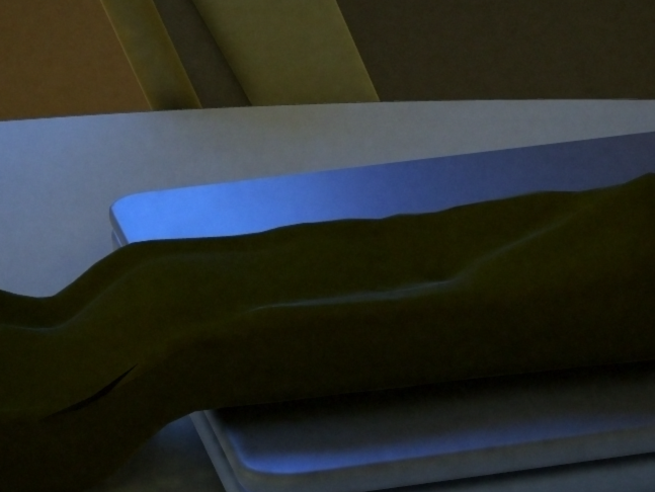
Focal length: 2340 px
Operator: Please compute the straight-line distance between the point at (553, 438) and the green cloth near (269, 338).
Robot: My estimate is 2.4 in.
Operator: I'd like to know how much farther the point at (114, 17) is than the point at (214, 294) from where the camera is.
Robot: by 11.5 in
Operator: So is the green cloth near (269, 338) further from the camera than 10 in, would you say?
Robot: yes
Operator: i need the depth for the point at (309, 370)
Robot: It's about 18.5 in away.
